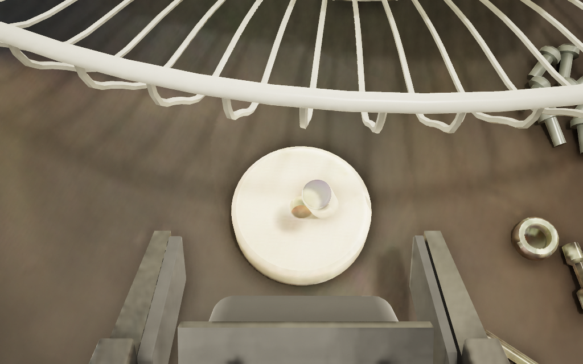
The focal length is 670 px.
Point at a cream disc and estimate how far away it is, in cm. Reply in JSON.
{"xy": [318, 206], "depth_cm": 17.9}
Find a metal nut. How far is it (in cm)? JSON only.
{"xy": [529, 236], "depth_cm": 20.4}
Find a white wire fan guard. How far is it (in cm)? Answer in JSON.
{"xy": [537, 103], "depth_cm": 11.9}
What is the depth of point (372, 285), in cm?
19.9
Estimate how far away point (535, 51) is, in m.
0.182
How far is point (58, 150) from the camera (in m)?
0.217
